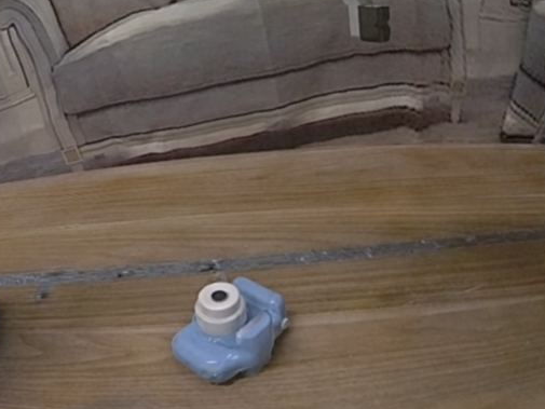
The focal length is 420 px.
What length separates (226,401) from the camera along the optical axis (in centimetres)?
25.2

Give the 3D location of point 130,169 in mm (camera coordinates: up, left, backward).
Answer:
(52, 205, -588)

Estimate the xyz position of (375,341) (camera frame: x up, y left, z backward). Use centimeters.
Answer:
(-9.8, -7.9, -29.8)

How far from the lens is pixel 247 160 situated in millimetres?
591

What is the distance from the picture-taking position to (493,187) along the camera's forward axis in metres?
0.506

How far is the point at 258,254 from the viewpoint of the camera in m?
0.396

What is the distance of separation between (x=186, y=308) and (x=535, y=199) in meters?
0.450

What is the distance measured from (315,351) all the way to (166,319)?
121 millimetres

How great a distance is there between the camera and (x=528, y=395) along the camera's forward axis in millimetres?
244

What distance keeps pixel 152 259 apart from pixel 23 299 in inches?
5.24

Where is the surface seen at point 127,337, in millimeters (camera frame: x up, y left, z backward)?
(-103, 110, -302)

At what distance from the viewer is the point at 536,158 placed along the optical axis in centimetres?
59.1

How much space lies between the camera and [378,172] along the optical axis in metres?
0.545

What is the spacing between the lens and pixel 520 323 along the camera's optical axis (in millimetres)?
304

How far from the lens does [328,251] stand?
0.396 meters

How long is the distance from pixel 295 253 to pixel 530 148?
49.7cm

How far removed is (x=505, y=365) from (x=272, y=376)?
0.177 m
